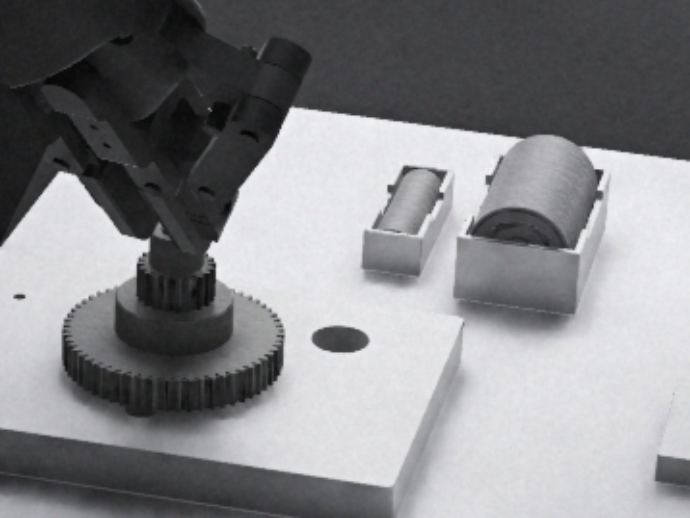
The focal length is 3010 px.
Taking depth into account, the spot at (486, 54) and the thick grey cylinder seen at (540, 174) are 19.7 cm apart.
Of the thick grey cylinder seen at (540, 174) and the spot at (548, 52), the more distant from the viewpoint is the spot at (548, 52).
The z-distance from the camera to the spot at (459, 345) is 88.8 cm.
